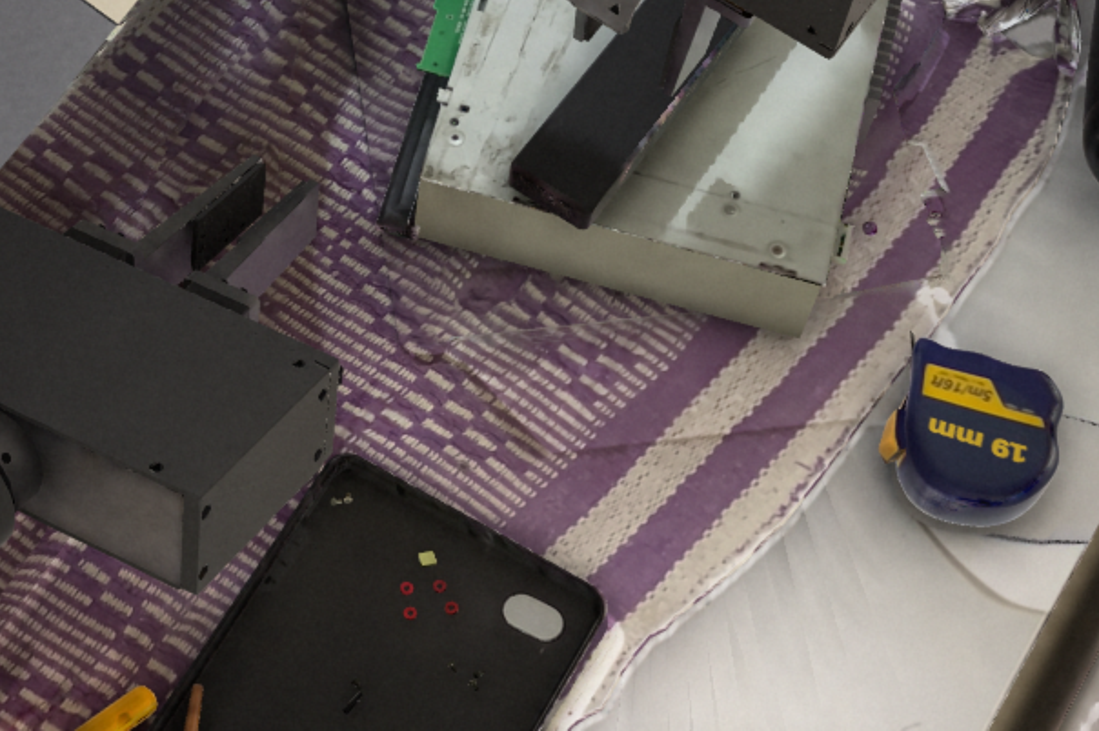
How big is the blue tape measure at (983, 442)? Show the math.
Physical size ~ 6.6 cm
Edge pixels: (892, 415), (1058, 465)
Size in the image = sqrt((1058 - 892)**2 + (465 - 415)**2) = 173 px
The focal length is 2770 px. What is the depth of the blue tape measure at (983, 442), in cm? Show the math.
Depth = focal length * physical size / size in the image = 2770 * 6.6 / 173 = 105.7 cm
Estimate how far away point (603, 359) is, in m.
1.10
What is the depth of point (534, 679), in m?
1.03
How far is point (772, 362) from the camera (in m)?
1.10
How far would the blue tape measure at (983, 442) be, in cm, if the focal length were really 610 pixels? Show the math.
Depth = focal length * physical size / size in the image = 610 * 6.6 / 173 = 23.3 cm
